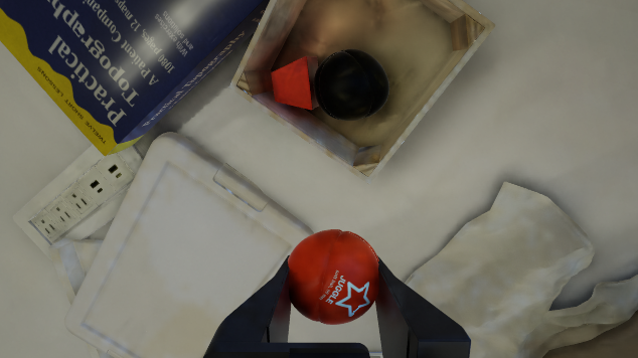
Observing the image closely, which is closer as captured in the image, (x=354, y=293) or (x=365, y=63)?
(x=354, y=293)

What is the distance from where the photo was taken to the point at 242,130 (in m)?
0.328

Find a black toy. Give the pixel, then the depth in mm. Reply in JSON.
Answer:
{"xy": [339, 85], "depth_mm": 240}

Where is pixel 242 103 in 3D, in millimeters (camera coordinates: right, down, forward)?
(-75, -73, 319)

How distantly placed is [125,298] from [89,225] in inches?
4.06

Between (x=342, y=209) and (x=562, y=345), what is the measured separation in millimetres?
260

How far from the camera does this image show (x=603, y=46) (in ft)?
0.801

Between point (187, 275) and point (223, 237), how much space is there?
2.87 inches

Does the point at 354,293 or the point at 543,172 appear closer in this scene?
the point at 354,293

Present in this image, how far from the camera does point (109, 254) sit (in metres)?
0.386

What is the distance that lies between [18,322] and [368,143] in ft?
2.101

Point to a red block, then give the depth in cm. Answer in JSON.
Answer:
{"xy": [291, 79], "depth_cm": 25.8}

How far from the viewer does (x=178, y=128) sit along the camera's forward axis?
13.48 inches

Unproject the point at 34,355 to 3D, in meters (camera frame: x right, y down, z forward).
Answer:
(-0.489, 0.304, 0.550)

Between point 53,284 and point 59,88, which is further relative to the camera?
point 53,284

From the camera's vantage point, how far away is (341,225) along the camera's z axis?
0.341 m

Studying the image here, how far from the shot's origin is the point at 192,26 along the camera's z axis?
0.258 m

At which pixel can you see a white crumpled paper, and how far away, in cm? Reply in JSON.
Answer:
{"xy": [522, 232], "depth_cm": 28.3}

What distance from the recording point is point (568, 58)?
251 mm

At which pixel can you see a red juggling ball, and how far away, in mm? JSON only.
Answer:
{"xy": [347, 273], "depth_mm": 166}

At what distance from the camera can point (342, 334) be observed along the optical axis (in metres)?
0.392
